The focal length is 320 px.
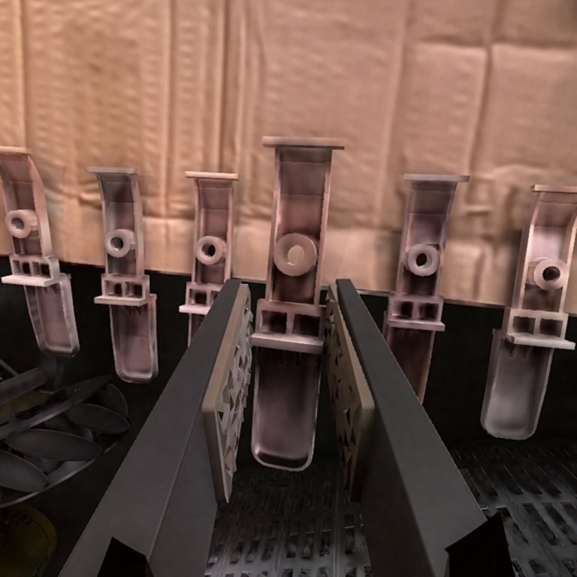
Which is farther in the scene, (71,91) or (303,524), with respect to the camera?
(303,524)

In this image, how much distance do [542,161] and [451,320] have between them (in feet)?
1.181

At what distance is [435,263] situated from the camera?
4.73 inches

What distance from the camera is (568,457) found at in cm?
40.3

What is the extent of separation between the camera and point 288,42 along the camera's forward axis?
0.409 ft

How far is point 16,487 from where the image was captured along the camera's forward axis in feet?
1.155

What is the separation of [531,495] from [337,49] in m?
0.473

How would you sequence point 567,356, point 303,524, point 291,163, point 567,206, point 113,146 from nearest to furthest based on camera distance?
point 291,163
point 567,206
point 113,146
point 303,524
point 567,356

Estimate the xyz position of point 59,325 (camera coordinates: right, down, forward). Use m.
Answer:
(-0.116, 0.019, 0.162)

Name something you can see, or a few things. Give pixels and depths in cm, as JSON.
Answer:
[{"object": "clip", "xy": [524, 354], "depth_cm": 13.0}]

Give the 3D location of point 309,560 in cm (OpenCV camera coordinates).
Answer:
(2.3, 28.7, 33.9)

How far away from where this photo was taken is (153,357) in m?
0.155

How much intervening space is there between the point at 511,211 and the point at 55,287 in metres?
0.204

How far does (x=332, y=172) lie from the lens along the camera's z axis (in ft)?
0.429

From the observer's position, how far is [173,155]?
136mm

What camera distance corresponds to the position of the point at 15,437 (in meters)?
0.352

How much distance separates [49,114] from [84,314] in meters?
0.479

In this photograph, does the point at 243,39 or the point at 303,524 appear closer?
the point at 243,39
